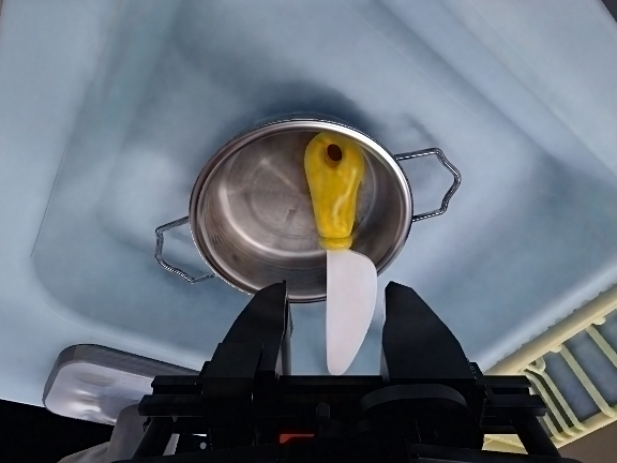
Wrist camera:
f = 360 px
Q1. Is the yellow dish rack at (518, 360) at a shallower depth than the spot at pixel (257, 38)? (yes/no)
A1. No.

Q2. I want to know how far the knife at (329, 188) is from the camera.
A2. Approximately 16.1 centimeters.

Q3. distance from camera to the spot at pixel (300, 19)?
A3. Approximately 14.0 centimeters.

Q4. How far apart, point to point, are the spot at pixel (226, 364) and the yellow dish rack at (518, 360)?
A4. Approximately 16.6 centimeters.

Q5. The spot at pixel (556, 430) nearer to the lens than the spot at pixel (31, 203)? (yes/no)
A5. No.

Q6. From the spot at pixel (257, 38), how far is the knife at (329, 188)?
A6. Approximately 6.7 centimeters.

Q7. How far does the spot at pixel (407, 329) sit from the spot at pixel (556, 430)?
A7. Approximately 24.5 centimeters.

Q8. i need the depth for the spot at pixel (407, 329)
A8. Approximately 10.0 centimeters.

